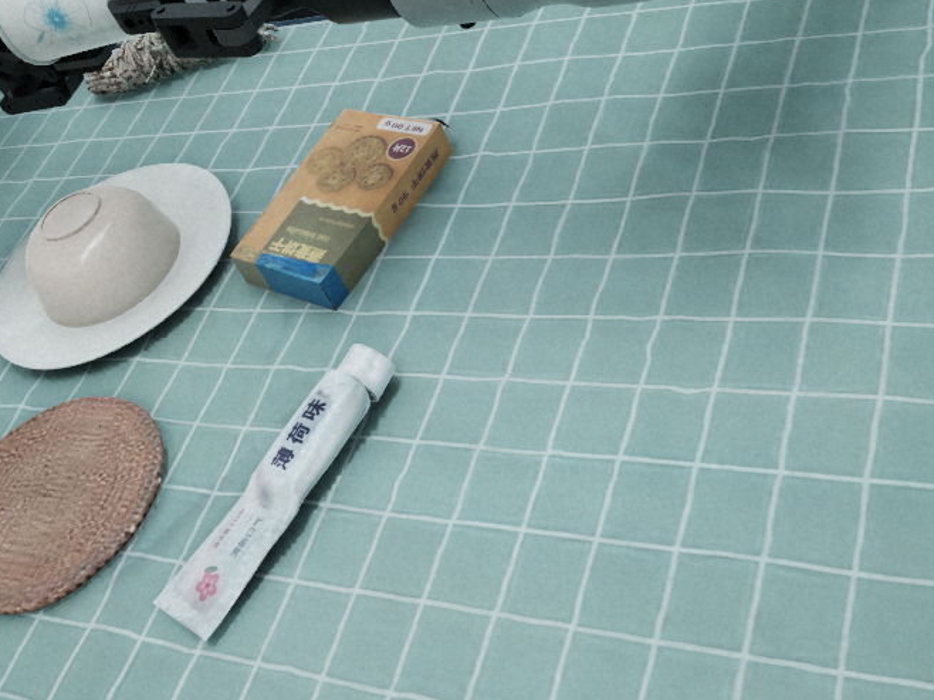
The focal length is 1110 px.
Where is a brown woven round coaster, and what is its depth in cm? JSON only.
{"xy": [39, 473], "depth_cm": 71.0}
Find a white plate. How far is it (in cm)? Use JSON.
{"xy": [195, 193], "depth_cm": 84.3}
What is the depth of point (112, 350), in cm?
75.1
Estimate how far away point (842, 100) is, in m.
0.67
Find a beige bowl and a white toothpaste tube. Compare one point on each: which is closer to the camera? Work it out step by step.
Beige bowl: pixel (129, 234), depth: about 78.2 cm
White toothpaste tube: pixel (226, 555), depth: about 60.3 cm
Comparison: 60.3 < 78.2
Closer to the camera: white toothpaste tube
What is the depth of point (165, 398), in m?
0.72
